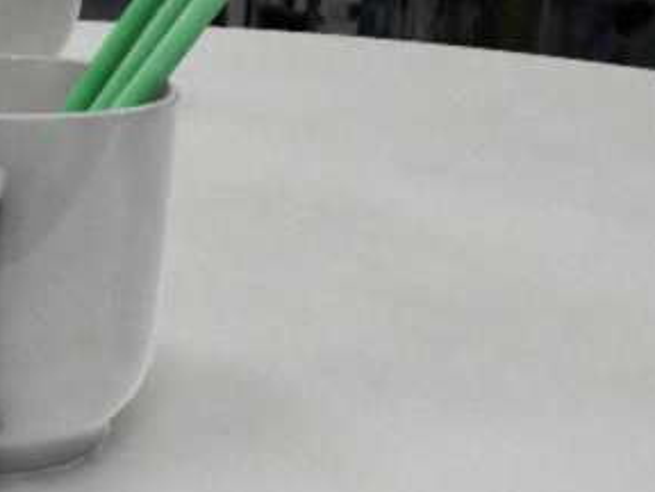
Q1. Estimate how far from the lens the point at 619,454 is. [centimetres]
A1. 37.7 centimetres

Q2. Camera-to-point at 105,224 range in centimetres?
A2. 29.7 centimetres

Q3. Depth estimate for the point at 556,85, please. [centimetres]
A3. 109.3 centimetres

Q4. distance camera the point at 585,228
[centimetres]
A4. 62.6 centimetres

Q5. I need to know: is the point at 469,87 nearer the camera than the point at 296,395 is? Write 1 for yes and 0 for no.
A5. 0

